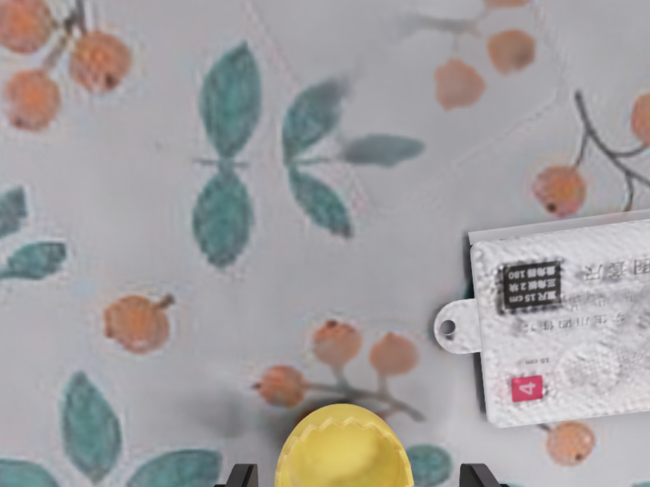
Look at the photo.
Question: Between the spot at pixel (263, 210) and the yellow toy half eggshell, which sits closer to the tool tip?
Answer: yellow toy half eggshell

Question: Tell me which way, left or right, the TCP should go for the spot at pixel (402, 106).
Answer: right

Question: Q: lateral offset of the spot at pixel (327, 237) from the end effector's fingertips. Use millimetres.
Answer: 11 left

